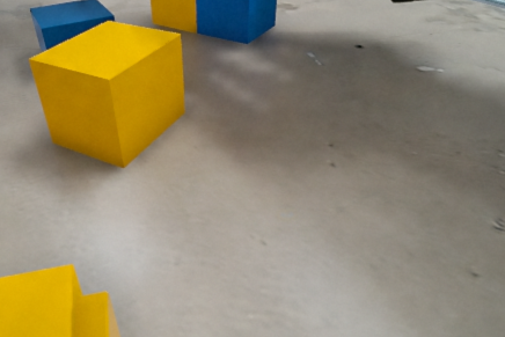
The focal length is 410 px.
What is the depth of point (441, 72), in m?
0.182
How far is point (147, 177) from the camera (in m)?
0.130
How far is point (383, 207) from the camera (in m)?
0.116
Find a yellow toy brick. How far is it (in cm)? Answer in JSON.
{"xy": [116, 118], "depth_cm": 12.3}
